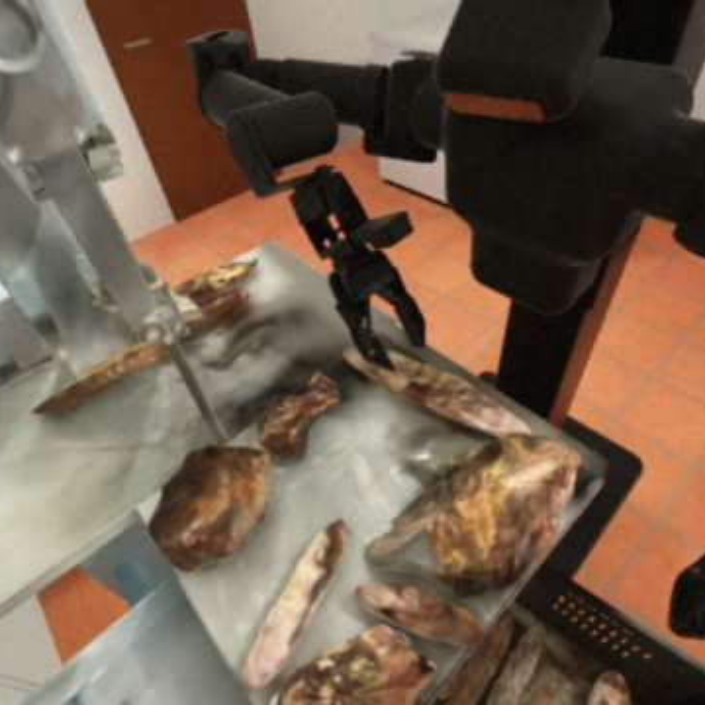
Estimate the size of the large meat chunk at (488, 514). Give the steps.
Real size ≈ 22.4 cm
Endpoints: (431, 577), (559, 439)
Size in pixels = √((559 - 431)² + (577 - 439)²) = 188 px
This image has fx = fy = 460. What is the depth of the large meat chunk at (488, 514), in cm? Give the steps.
Depth = focal length · real size / size in pixels = 460 · 22.4 / 188 = 54.8 cm
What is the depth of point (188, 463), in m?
0.604
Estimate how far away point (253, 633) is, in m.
0.507
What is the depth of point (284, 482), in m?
0.632
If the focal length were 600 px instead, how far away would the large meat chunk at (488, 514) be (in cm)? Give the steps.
Depth = focal length · real size / size in pixels = 600 · 22.4 / 188 = 71.5 cm
